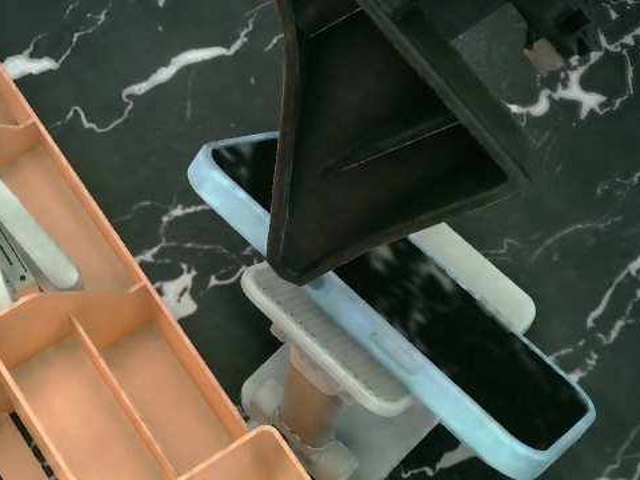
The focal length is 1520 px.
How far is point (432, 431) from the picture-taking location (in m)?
0.582

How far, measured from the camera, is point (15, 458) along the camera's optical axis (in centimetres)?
56.7

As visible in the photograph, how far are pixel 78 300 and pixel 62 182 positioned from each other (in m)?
0.079

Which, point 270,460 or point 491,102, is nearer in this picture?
point 491,102

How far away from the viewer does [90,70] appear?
63.6 centimetres

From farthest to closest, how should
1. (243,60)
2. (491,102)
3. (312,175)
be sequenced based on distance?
(243,60), (312,175), (491,102)

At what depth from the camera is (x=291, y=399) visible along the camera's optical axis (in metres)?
0.525

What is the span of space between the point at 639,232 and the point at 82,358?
0.230 meters

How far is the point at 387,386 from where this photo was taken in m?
0.467

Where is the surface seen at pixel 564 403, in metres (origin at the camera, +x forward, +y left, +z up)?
(0.508, -0.081, -0.054)

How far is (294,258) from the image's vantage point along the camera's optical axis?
0.398m

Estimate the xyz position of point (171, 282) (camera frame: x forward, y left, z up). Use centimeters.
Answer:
(60.1, 5.9, -1.7)

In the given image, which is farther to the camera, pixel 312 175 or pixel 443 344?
pixel 443 344

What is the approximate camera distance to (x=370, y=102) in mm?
367

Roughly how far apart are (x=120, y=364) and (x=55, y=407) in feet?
0.159

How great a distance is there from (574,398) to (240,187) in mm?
134

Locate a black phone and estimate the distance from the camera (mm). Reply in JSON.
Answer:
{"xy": [384, 307], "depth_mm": 483}

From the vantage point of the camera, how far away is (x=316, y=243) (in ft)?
1.293
